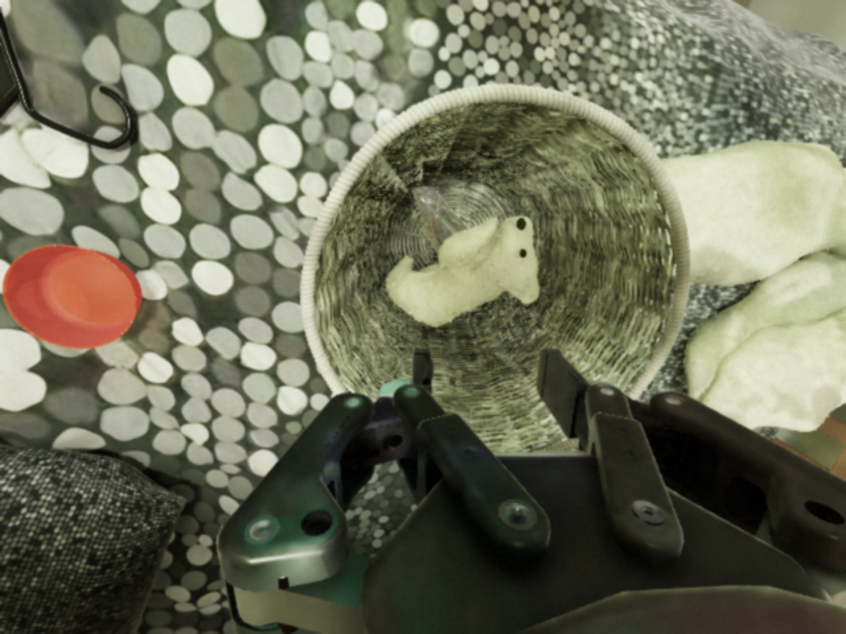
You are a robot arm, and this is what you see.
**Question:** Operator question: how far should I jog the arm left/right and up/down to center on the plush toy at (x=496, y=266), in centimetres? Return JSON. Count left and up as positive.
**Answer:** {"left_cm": -5.5, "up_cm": 0.4}

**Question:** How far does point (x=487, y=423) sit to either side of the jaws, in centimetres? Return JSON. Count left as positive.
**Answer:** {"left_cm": -3.6}

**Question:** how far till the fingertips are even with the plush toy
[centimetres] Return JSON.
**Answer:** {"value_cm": 22.7}

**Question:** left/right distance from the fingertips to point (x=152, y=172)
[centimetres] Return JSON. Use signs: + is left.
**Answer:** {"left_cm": 31.8}

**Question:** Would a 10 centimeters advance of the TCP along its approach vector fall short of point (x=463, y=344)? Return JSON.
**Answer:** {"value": true}

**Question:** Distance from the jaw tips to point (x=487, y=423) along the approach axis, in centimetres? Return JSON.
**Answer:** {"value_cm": 13.9}

